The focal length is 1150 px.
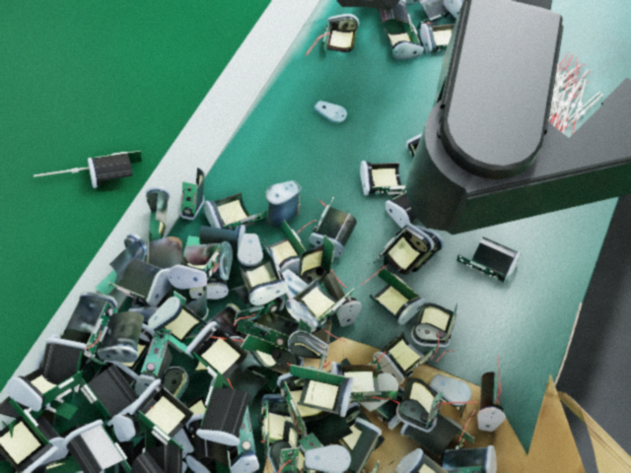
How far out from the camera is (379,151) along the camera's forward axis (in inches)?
47.86

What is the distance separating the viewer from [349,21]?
1.307 meters

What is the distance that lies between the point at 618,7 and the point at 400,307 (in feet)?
1.778

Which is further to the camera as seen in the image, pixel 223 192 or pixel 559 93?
pixel 559 93

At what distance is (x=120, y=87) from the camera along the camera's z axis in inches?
49.65

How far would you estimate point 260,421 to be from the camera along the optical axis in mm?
1004

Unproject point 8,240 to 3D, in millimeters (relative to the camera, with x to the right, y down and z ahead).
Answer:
(-300, 4, 1127)

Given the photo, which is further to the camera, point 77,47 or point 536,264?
point 77,47

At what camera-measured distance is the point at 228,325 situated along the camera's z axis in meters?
1.049

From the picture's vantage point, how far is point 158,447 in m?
0.924

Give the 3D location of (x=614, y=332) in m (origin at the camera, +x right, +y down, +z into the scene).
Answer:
(0.439, 0.141, 1.692)

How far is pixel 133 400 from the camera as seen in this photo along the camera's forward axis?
984 mm

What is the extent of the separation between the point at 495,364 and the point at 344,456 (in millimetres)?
225

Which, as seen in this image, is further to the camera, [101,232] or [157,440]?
[101,232]

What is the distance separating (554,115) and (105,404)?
59.5 cm

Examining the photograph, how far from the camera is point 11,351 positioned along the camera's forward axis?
41.48 inches

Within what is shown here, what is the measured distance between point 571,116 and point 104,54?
0.522 metres
